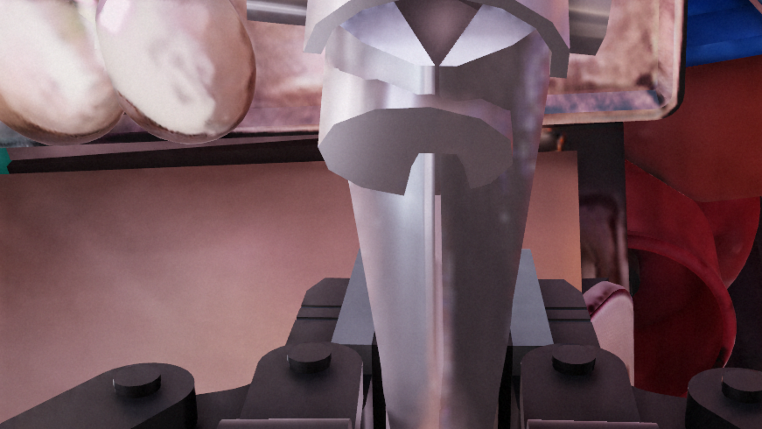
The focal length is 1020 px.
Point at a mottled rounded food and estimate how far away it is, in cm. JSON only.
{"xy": [200, 59], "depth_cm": 49.9}
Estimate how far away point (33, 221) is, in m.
0.554
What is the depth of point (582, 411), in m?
0.107
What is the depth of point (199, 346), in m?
0.482
